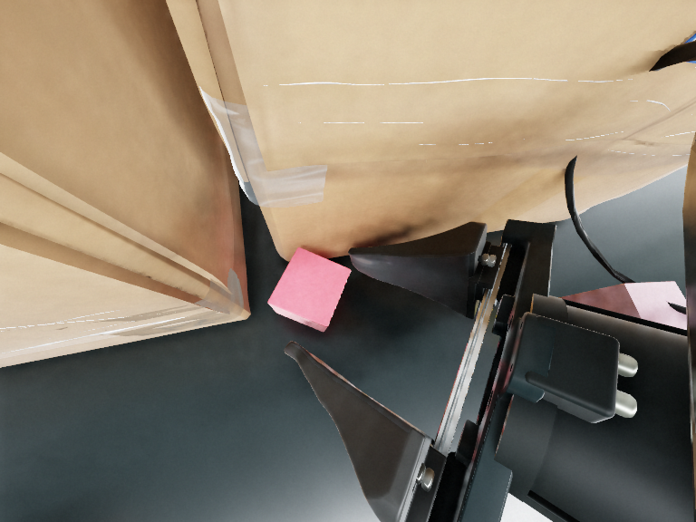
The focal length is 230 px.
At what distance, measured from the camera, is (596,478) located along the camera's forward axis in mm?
49

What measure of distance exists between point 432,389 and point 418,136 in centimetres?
15.2

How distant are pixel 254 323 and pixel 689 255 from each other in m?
0.17

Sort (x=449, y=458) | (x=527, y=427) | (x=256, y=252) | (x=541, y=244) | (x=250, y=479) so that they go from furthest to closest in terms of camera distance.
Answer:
(x=256, y=252) > (x=250, y=479) > (x=541, y=244) > (x=449, y=458) > (x=527, y=427)

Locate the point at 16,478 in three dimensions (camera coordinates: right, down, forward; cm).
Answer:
(-15.8, 10.3, 11.0)

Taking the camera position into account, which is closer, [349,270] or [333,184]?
[333,184]

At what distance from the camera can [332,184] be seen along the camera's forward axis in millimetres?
88

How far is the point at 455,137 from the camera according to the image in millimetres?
70

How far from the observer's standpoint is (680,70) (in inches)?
2.49

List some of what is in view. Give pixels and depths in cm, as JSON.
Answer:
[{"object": "pink cube", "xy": [301, 293], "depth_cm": 12.5}]

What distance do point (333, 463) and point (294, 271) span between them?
0.11m

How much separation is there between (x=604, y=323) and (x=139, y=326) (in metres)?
0.15

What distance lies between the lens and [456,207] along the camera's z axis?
13.2cm

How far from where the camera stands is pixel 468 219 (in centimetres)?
15.6

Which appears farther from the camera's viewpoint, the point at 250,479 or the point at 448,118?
the point at 250,479

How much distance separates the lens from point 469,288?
0.11 metres

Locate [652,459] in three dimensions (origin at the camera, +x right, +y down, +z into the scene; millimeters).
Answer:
(60, 39, 46)

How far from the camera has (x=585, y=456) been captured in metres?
0.05
